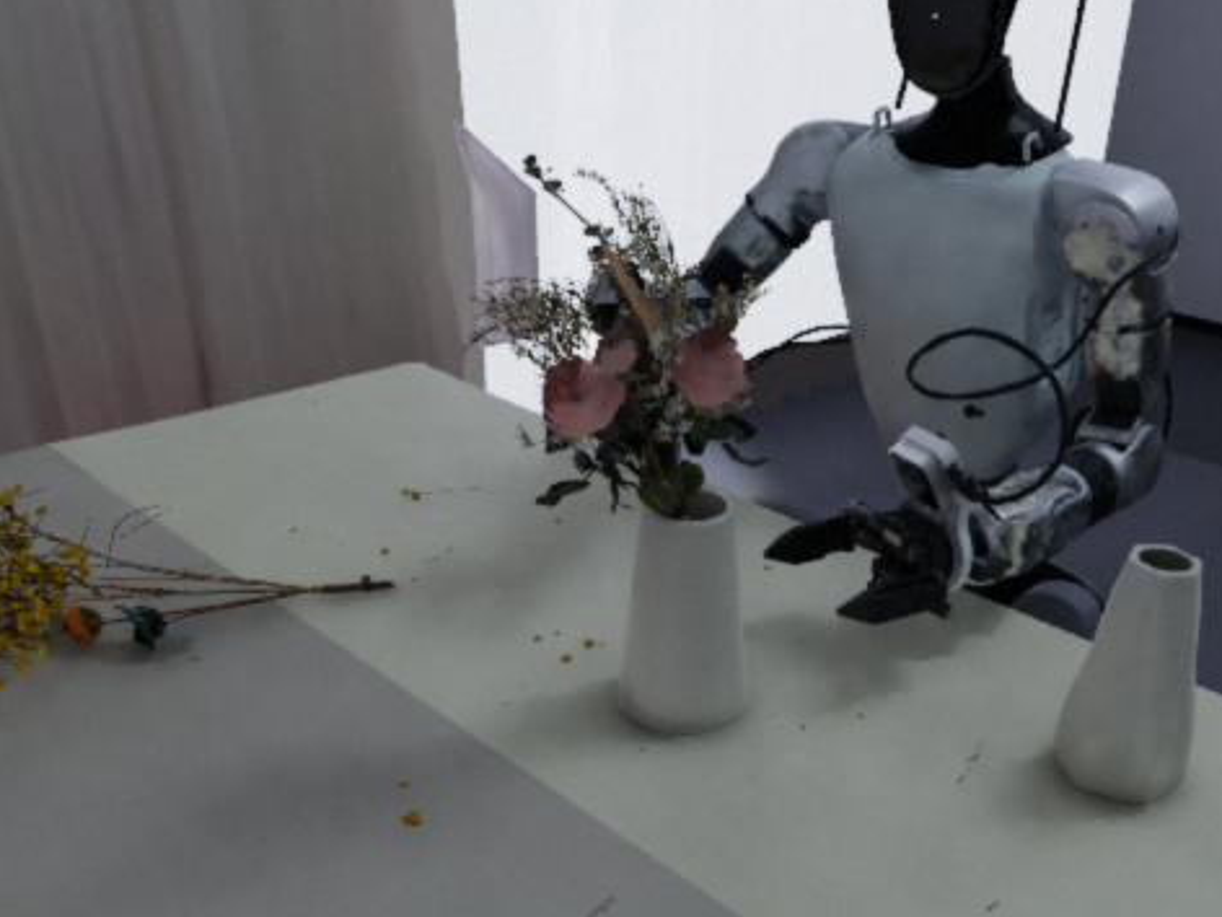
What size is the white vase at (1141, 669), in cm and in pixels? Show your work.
True size: about 15.2 cm
Edges: (1109, 797), (1172, 547)
Apparent size = sqrt((1172 - 1109)^2 + (797 - 547)^2) = 258 px
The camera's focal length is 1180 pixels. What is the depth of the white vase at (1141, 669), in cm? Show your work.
Distance = focal length * true size / apparent size = 1180 * 15.2 / 258 = 69.5 cm
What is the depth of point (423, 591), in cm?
87.1
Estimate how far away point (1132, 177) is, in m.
0.902
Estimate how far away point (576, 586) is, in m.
0.893
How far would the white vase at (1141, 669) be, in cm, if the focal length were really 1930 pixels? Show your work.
Distance = focal length * true size / apparent size = 1930 * 15.2 / 258 = 113.7 cm
